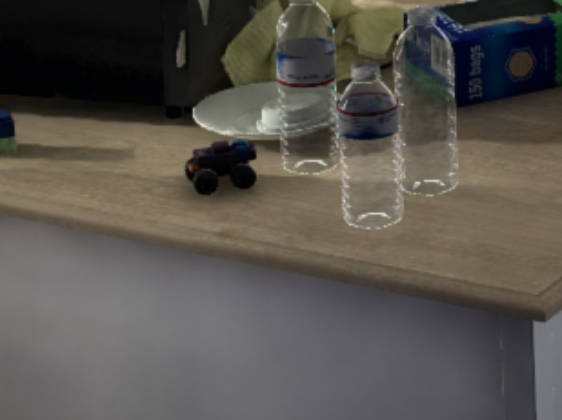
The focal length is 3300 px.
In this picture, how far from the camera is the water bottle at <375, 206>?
Roughly 3.39m from the viewpoint.

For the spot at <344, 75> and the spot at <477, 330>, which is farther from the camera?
Probably the spot at <344, 75>.

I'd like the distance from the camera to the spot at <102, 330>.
I'd estimate 3.59m.

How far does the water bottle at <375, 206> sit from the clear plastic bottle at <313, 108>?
Just about 0.18m.

